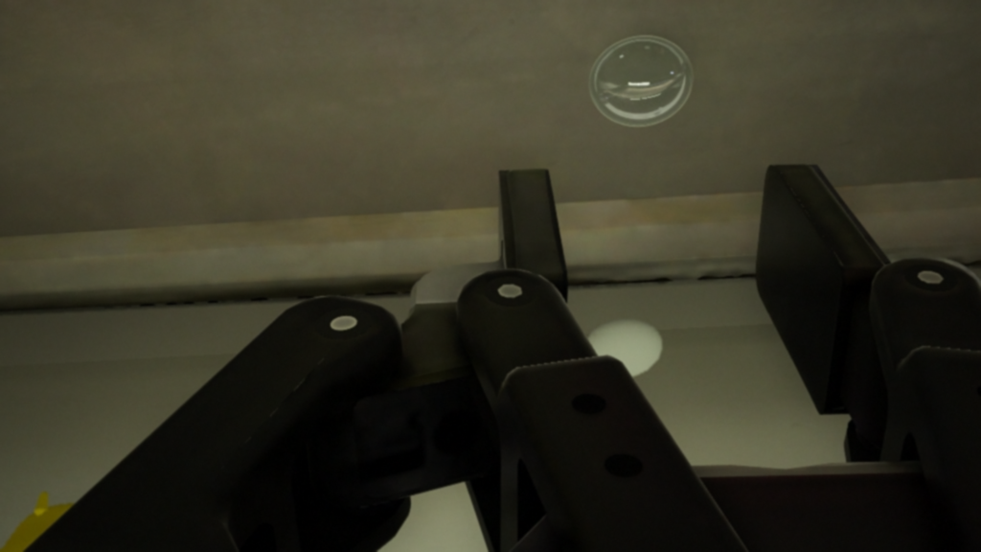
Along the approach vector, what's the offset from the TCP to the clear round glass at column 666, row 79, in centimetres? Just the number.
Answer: 3.2
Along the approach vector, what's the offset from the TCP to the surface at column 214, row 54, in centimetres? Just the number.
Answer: 4.0
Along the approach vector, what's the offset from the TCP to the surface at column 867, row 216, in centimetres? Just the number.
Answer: 4.7
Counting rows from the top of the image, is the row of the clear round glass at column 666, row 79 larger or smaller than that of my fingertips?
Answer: smaller
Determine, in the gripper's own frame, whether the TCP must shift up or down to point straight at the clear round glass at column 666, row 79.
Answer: up
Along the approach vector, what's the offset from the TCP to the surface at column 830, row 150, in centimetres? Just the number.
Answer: 5.1
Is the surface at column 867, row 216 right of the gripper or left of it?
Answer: right
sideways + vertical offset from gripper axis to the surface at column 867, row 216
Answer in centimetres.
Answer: 5.3 right and 2.1 down
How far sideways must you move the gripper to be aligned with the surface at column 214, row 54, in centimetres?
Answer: 7.3 left
